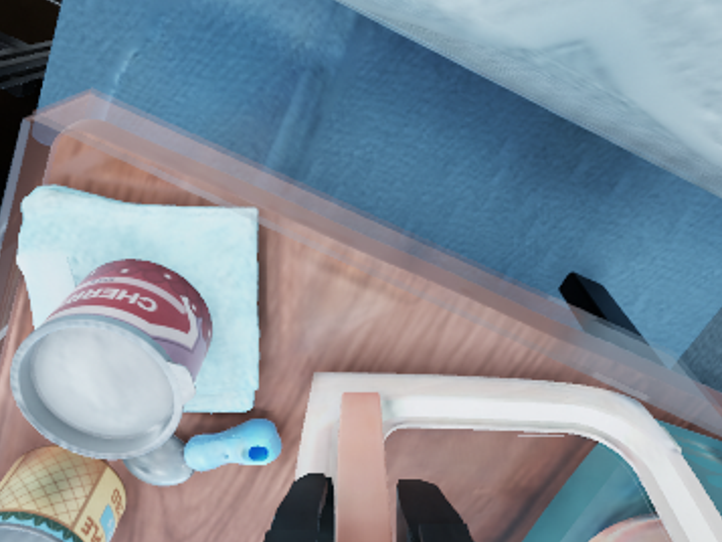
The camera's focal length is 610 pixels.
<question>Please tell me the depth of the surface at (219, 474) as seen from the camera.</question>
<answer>About 0.337 meters.</answer>
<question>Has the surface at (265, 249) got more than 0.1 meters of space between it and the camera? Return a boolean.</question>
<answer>True</answer>
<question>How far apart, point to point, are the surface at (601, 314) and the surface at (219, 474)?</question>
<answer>They're about 0.304 meters apart.</answer>
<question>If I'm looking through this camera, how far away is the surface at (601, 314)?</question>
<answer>Approximately 0.468 meters.</answer>
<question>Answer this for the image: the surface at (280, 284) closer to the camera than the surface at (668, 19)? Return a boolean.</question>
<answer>False</answer>
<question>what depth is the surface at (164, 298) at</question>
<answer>I'd estimate 0.252 meters.</answer>
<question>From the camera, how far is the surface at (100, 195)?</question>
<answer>0.268 meters.</answer>
